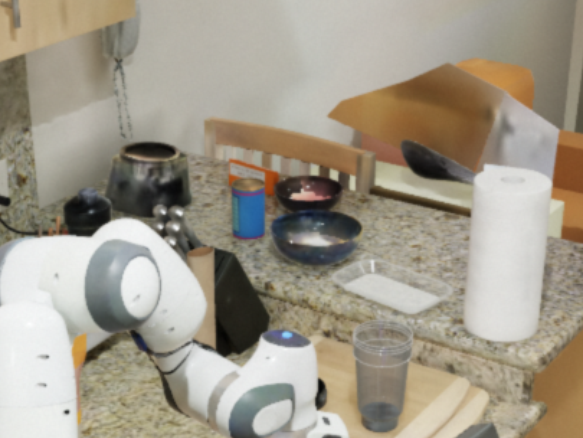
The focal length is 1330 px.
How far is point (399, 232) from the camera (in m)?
2.799
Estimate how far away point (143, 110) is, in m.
3.136
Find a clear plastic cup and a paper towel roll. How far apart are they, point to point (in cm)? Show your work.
Clear plastic cup: at (382, 405), depth ≈ 220.7 cm
Paper towel roll: at (508, 203), depth ≈ 224.4 cm
Gap in the image plane ≈ 40.1 cm
Depth gap = 224.4 − 220.7 = 3.7 cm
Distance = √(gap in the image plane² + depth gap²) = √(40.1² + 3.7²) = 40.3 cm
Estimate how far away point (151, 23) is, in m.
3.082
